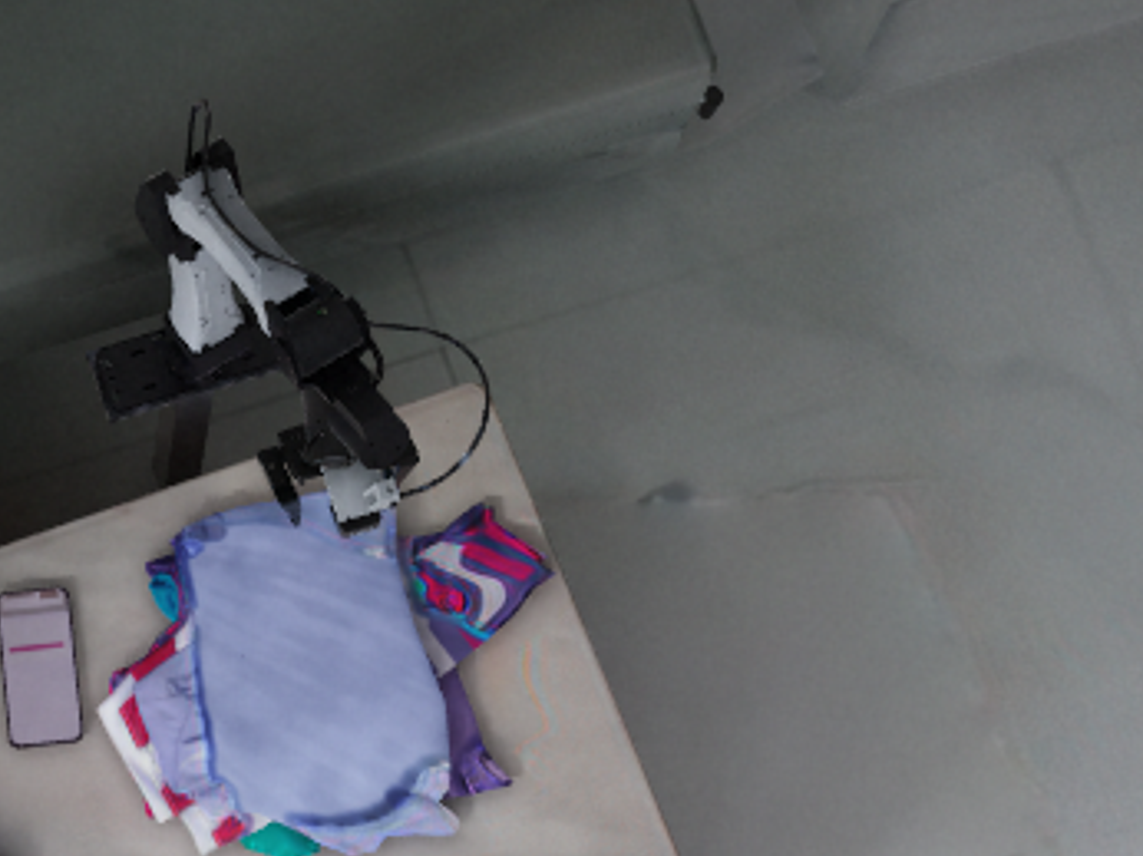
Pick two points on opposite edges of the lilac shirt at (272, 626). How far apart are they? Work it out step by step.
Real size: about 36.8 cm
Endpoints: (244, 506), (323, 845)
Size in pixels = sqrt((323 - 244)^2 + (845 - 506)^2) = 348 px
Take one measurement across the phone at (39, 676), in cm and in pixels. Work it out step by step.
Real size: about 16.8 cm
Endpoints: (31, 588), (47, 746)
Size in pixels = sqrt((47 - 31)^2 + (746 - 588)^2) = 159 px
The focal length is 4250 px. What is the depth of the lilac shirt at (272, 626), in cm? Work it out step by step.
Distance = focal length * real size / size in pixels = 4250 * 36.8 / 348 = 449.4 cm
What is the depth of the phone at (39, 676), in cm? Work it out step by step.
Distance = focal length * real size / size in pixels = 4250 * 16.8 / 159 = 449.1 cm
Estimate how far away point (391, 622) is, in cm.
444.2
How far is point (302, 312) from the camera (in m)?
4.002
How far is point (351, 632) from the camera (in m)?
4.430
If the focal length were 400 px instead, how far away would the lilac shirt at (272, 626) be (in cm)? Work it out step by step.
Distance = focal length * real size / size in pixels = 400 * 36.8 / 348 = 42.3 cm
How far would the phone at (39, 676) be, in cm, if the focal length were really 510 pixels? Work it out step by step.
Distance = focal length * real size / size in pixels = 510 * 16.8 / 159 = 53.9 cm
